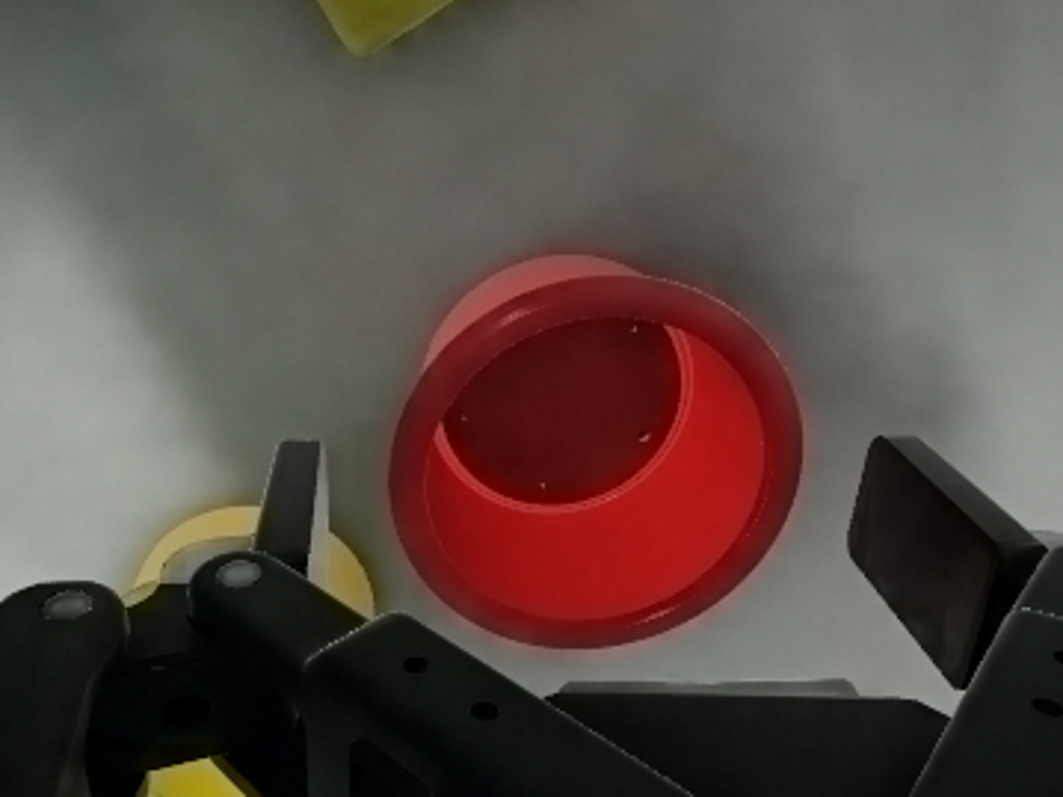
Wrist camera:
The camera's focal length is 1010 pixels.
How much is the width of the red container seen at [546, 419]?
68 mm.
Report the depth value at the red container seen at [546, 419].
203 mm.
